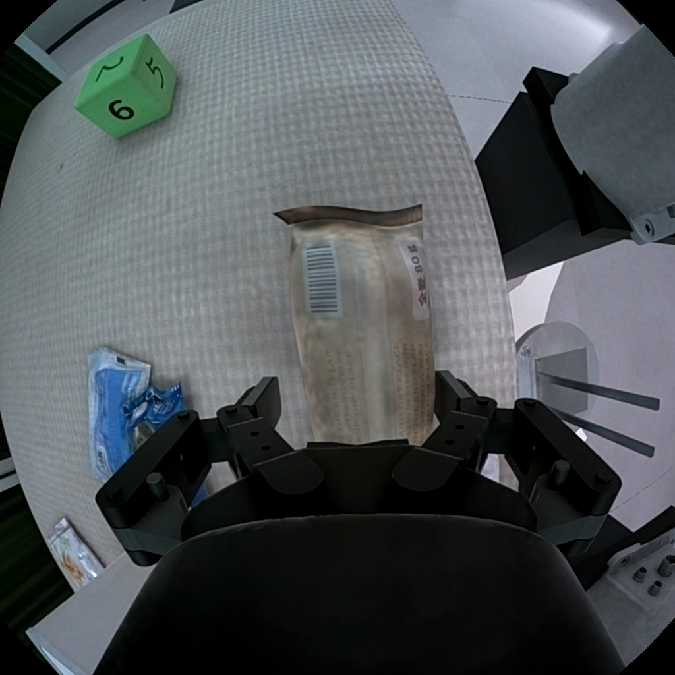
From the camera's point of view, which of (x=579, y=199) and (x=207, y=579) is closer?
(x=207, y=579)

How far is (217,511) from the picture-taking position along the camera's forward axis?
57 millimetres

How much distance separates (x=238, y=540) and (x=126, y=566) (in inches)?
9.95

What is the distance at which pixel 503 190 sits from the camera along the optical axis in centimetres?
28.0

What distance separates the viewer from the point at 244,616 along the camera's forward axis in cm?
1.6

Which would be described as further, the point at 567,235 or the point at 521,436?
the point at 567,235

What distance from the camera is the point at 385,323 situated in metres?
0.126

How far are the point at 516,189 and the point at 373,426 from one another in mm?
289

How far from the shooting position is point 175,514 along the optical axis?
2.42 inches

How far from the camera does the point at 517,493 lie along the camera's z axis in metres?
0.056

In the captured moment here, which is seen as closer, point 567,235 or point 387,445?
point 387,445

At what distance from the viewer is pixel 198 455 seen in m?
0.101

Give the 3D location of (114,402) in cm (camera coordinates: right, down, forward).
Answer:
(-18.2, 5.3, 19.6)

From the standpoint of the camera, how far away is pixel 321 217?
14.6 centimetres

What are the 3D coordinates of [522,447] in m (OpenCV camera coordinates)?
(0.069, 0.041, 0.093)

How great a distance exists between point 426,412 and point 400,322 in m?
0.042

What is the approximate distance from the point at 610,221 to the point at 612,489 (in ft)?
0.736
